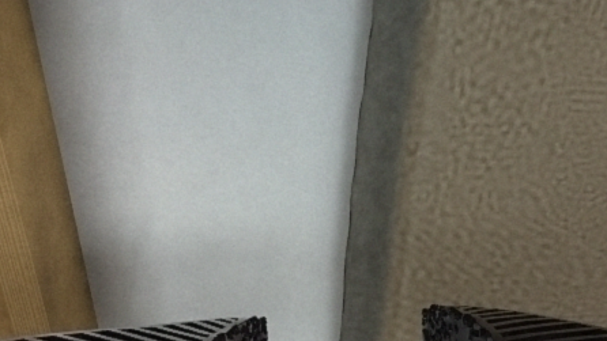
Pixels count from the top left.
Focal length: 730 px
**Question:** What is the distance between the camera and point [230, 129]?
(A) 17 centimetres (B) 12 centimetres
**Answer:** A

**Question:** What is the distance between the camera and the wooden tray wall at [49, 290]?
(A) 17 centimetres (B) 29 centimetres
**Answer:** A

**Question:** What is the distance between the camera and point [131, 250]?
(A) 39 centimetres (B) 19 centimetres
**Answer:** B

**Question:** What is the distance between the camera and point [584, 36]?
(A) 4 centimetres (B) 15 centimetres (C) 27 centimetres (D) 8 centimetres
**Answer:** B

**Question:** What is the distance between the camera and point [575, 33]?
(A) 25 centimetres (B) 70 centimetres (C) 15 centimetres (D) 42 centimetres
**Answer:** C

